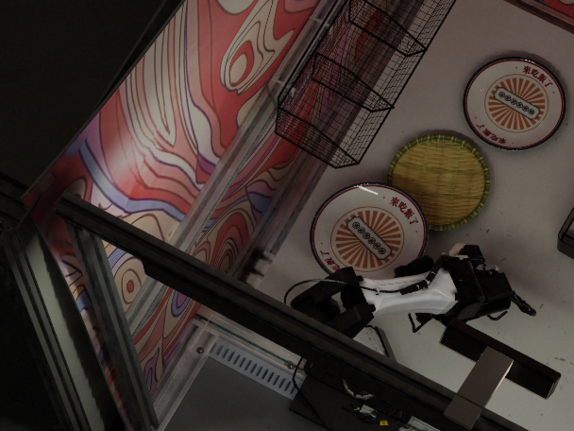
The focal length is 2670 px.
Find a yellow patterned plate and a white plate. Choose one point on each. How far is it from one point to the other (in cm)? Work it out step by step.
Yellow patterned plate: at (435, 164), depth ≈ 462.1 cm
White plate: at (506, 94), depth ≈ 466.8 cm
Offset in the image plane ≈ 17.7 cm
Depth offset = 466.8 - 462.1 = 4.7 cm
Straight-line distance = √(offset in the image plane² + depth offset²) = √(17.7² + 4.7²) = 18.3 cm
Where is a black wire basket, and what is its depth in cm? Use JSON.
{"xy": [386, 43], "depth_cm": 442.0}
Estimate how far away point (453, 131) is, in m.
4.652
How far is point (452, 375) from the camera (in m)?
4.493
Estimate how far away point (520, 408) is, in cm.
447.1
